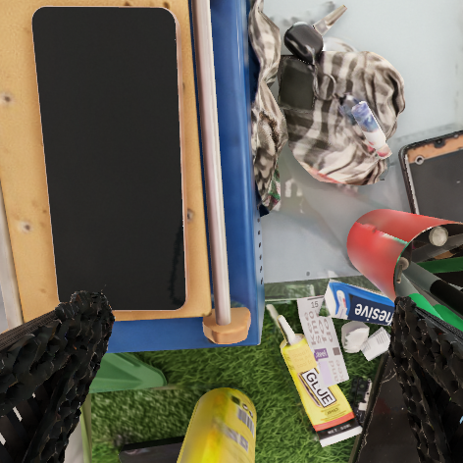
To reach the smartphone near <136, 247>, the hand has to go left.
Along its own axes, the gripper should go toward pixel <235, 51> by 1 in to the left and 3 in up.
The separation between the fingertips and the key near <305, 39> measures 9 in.
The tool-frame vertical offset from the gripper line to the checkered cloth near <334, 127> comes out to 1 in up.
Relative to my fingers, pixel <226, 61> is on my left.
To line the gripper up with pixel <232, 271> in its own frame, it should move 1 in to the left and 2 in down.
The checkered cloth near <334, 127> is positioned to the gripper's right.
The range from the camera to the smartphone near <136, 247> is 7 in.
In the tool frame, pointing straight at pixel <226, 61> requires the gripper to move up.
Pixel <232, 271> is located 4 in from the end effector's fingertips.
